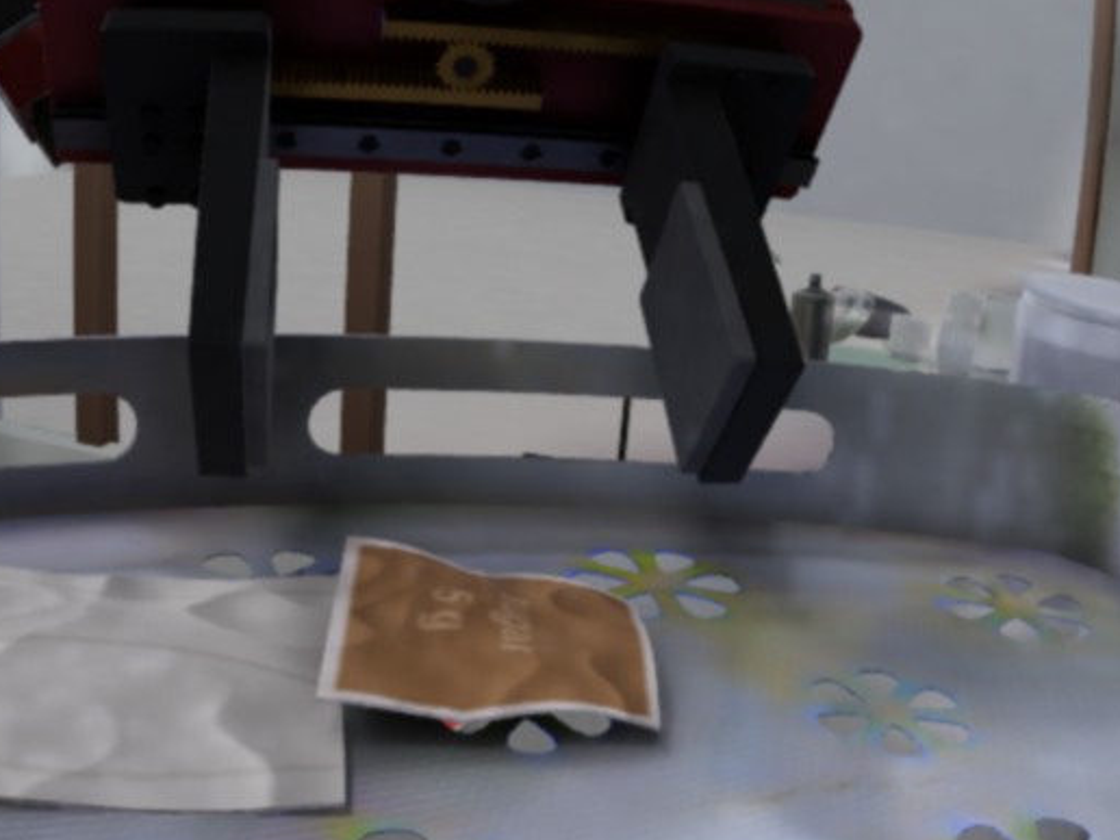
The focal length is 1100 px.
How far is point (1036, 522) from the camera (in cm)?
19.1
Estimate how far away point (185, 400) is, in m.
0.19
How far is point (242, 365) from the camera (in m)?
0.13
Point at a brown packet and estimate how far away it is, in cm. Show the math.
Location: (584, 647)
Opposite edges: (332, 617), (655, 669)
Span in the image = √((655 - 332)² + (669 - 617)²) = 327 px
True span ≈ 4.2 cm
Distance = focal length × true span / span in the image = 1100 × 4.2 / 327 = 14.1 cm
